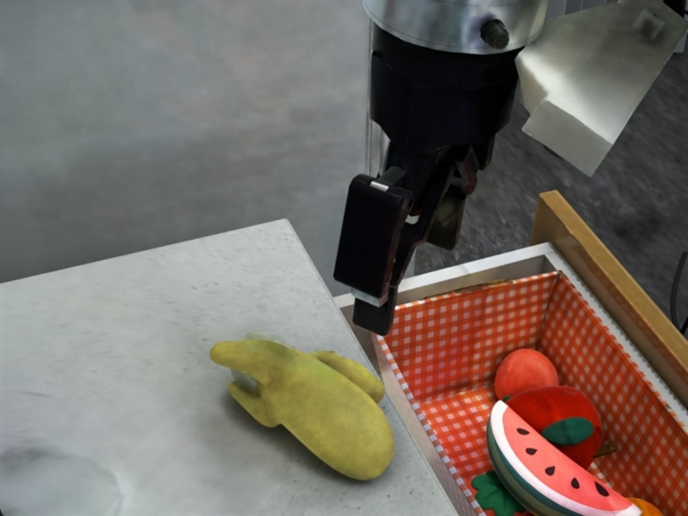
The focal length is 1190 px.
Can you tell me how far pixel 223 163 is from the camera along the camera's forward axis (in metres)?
0.974

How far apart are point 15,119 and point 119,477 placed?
291 millimetres

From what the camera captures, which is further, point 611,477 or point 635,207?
point 635,207

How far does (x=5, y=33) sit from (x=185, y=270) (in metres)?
0.212

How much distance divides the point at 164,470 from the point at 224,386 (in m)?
0.079

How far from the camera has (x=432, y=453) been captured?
871mm

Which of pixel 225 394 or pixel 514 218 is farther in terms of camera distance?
pixel 514 218

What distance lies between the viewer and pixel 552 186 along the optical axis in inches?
95.54

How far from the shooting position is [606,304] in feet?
3.163

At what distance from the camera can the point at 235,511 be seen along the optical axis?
0.723m

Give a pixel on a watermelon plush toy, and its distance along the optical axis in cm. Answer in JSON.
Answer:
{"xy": [523, 474], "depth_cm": 84.9}

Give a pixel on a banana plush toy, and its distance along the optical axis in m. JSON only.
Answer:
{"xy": [277, 393], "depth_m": 0.731}

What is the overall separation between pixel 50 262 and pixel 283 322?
234 millimetres

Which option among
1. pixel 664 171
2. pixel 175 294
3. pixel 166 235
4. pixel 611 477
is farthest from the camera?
pixel 664 171

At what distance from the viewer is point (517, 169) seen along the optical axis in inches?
97.09

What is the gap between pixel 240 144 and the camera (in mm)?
969

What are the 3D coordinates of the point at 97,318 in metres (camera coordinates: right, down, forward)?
(-0.175, 0.043, 0.845)

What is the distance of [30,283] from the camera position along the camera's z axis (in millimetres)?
871

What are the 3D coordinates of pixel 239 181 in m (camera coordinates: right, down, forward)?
(-0.087, -0.064, 0.993)
